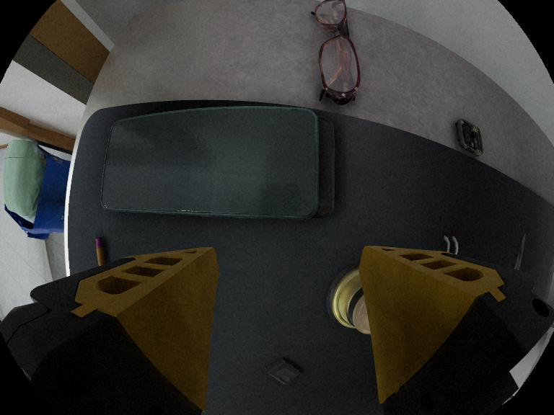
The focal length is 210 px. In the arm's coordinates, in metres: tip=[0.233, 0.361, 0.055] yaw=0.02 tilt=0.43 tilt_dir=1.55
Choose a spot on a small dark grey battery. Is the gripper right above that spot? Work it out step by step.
Small dark grey battery: pixel (285, 372)
Spot straight below the gripper: (283, 239)
Error right in the image: about 0.003 m
Error up in the image: about -0.122 m
Image right, in the arm's axes = (cos(yaw), sin(yaw)) = (cos(0.02), sin(0.02)) = (1.000, 0.020)
Image up, in the arm's axes = (-sin(yaw), cos(yaw)) = (-0.020, 1.000)
Move = error right * image right + error up * image up = 0.003 * (1.000, 0.020) + (-0.122) * (-0.020, 1.000) = (0.005, -0.122) m
New position = tip + move = (0.233, 0.361) + (0.005, -0.122) = (0.238, 0.239) m
Length of the move = sqrt(0.005^2 + (-0.122)^2) = 0.122 m
Lined up (within 0.02 m)? 0.122 >= 0.02, so no
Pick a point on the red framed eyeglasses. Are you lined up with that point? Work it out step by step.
Red framed eyeglasses: pixel (336, 61)
Spot straight below the gripper: (283, 239)
Error right in the image: about 0.043 m
Error up in the image: about 0.142 m
Image right, in the arm's axes = (cos(yaw), sin(yaw)) = (cos(0.02), sin(0.02)) = (1.000, 0.020)
Image up, in the arm's axes = (-sin(yaw), cos(yaw)) = (-0.020, 1.000)
Move = error right * image right + error up * image up = 0.043 * (1.000, 0.020) + 0.142 * (-0.020, 1.000) = (0.040, 0.143) m
New position = tip + move = (0.233, 0.361) + (0.040, 0.143) = (0.273, 0.504) m
Length of the move = sqrt(0.040^2 + 0.143^2) = 0.148 m
Lined up (within 0.02 m)? 0.148 >= 0.02, so no
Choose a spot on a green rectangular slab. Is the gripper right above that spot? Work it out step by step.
Green rectangular slab: pixel (200, 145)
Spot straight below the gripper: (283, 239)
Error right in the image: about -0.059 m
Error up in the image: about 0.066 m
Image right, in the arm's axes = (cos(yaw), sin(yaw)) = (cos(0.02), sin(0.02)) = (1.000, 0.020)
Image up, in the arm's axes = (-sin(yaw), cos(yaw)) = (-0.020, 1.000)
Move = error right * image right + error up * image up = -0.059 * (1.000, 0.020) + 0.066 * (-0.020, 1.000) = (-0.060, 0.065) m
New position = tip + move = (0.233, 0.361) + (-0.060, 0.065) = (0.173, 0.426) m
Length of the move = sqrt((-0.060)^2 + 0.065^2) = 0.088 m
Lined up (within 0.02 m)? 0.088 >= 0.02, so no
